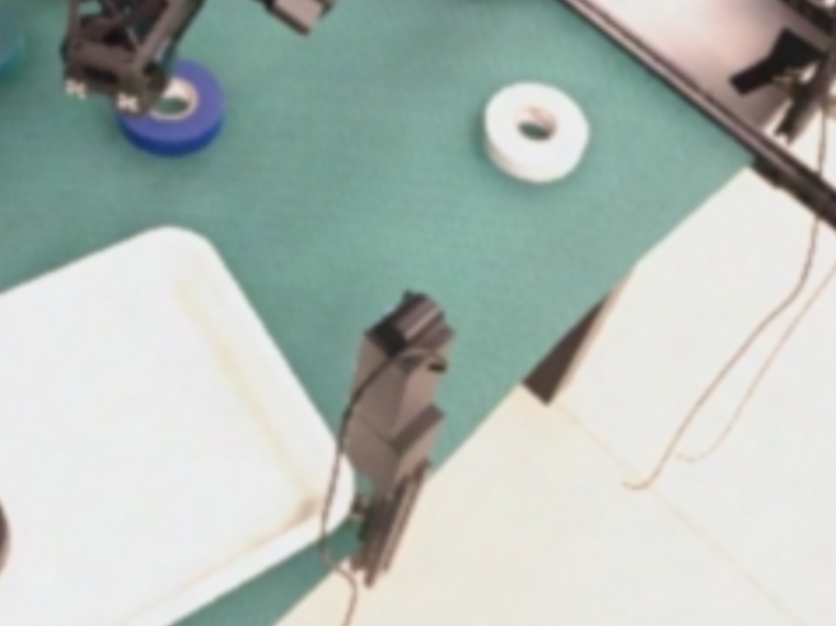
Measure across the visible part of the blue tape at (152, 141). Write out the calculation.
Actual span ~ 7.4 cm
Edges: (138, 146), (219, 83)
Span in the image = sqrt((219 - 138)**2 + (146 - 83)**2) = 103 px
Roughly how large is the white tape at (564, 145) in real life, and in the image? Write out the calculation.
Actual span ~ 7.3 cm
Edges: (486, 116), (580, 147)
Span in the image = sqrt((580 - 486)**2 + (147 - 116)**2) = 99 px
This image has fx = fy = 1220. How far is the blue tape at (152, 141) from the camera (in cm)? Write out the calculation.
Distance from the camera = focal length * actual span / span in the image = 1220 * 7.4 / 103 = 87.7 cm
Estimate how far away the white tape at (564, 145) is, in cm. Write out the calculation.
Distance from the camera = focal length * actual span / span in the image = 1220 * 7.3 / 99 = 90.0 cm
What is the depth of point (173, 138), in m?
0.841
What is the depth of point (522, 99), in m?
0.919
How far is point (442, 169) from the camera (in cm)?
89.3
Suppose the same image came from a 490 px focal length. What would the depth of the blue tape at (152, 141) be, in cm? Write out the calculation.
Distance from the camera = focal length * actual span / span in the image = 490 * 7.4 / 103 = 35.2 cm
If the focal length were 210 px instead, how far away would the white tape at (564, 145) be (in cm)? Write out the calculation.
Distance from the camera = focal length * actual span / span in the image = 210 * 7.3 / 99 = 15.5 cm
